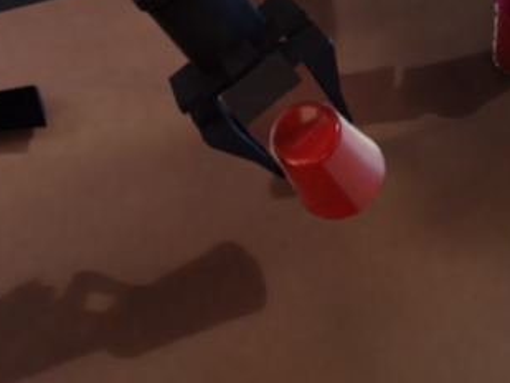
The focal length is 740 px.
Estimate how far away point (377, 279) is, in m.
0.641
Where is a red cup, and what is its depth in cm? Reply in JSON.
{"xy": [325, 169], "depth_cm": 52.5}
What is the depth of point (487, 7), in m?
0.841
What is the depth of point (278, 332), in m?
0.613
